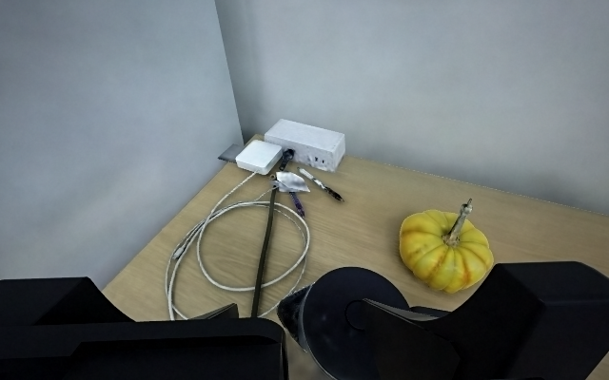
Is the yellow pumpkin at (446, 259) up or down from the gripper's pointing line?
down
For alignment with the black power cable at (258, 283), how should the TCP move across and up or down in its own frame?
2.3 in left, 6.0 in down
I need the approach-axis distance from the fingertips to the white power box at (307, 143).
16.9 in
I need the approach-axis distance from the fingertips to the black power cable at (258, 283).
6.6 in
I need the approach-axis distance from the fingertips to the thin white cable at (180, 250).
9.1 in
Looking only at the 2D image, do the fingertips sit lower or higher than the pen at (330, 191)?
lower
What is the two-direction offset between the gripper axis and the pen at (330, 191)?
2.7 in right, 3.6 in down
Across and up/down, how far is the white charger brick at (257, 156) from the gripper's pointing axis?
3.4 in left, 1.5 in down
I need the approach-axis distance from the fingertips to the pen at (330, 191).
13.8 in
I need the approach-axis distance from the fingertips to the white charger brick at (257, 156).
16.8 in
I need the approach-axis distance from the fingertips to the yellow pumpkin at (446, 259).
6.0 in
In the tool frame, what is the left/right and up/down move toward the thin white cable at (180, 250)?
7.7 in left, 5.4 in down
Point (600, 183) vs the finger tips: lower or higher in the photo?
higher
